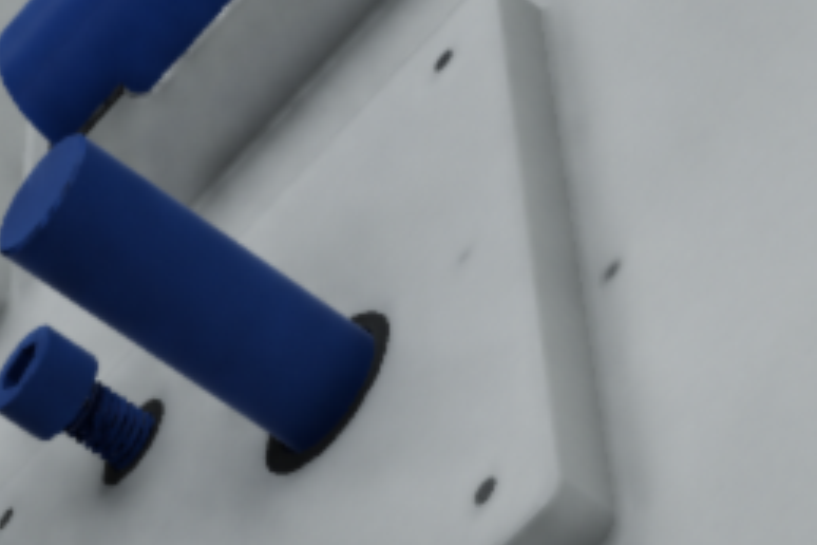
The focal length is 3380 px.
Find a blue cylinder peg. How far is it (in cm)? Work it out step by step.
Pixel: (267, 343)
Edge pixels: (22, 181), (351, 402)
Size in pixels = sqrt((351 - 22)^2 + (402 - 181)^2) = 396 px
True size ≈ 4.4 cm
Distance = focal length * true size / size in pixels = 3380 * 4.4 / 396 = 37.6 cm
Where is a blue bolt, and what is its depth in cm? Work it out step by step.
Pixel: (58, 397)
Edge pixels: (6, 358), (141, 448)
Size in pixels = sqrt((141 - 6)^2 + (448 - 358)^2) = 162 px
True size ≈ 2.1 cm
Distance = focal length * true size / size in pixels = 3380 * 2.1 / 162 = 43.8 cm
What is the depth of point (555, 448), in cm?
33.4
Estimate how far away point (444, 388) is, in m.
0.362
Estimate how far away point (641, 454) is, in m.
0.337
